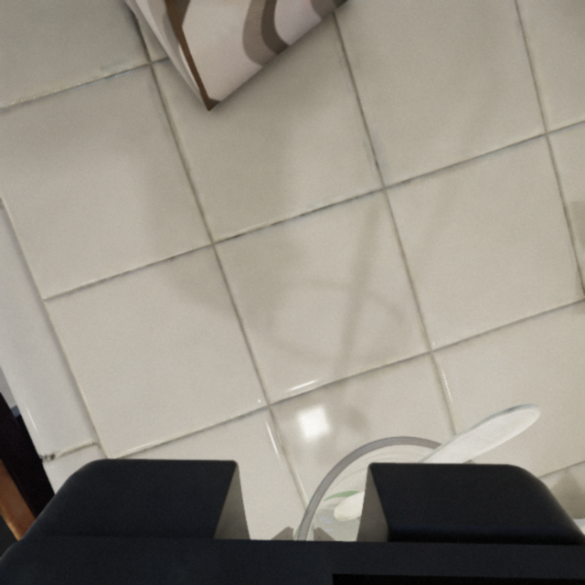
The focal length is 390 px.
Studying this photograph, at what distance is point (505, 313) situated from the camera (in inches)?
10.04

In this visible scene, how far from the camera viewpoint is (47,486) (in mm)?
510

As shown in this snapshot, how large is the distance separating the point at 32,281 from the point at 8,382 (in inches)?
2.57

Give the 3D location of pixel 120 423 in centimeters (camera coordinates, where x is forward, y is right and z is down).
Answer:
(24.8, -11.1, 8.4)

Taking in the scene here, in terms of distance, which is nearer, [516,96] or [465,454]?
[465,454]

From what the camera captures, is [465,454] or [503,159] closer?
[465,454]

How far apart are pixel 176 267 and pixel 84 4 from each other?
0.157 meters

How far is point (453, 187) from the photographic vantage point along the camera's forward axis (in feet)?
0.800

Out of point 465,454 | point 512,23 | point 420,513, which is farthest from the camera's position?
point 512,23

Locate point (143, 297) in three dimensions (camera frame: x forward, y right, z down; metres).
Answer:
(0.240, -0.092, 0.003)

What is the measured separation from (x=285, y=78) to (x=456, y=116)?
0.108 metres

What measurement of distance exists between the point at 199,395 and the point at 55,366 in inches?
3.58

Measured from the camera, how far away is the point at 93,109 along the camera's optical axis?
0.226 meters

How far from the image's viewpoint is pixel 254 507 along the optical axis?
0.259 metres

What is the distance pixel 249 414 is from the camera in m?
0.253

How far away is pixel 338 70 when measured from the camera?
232 mm

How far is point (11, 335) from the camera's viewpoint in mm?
235
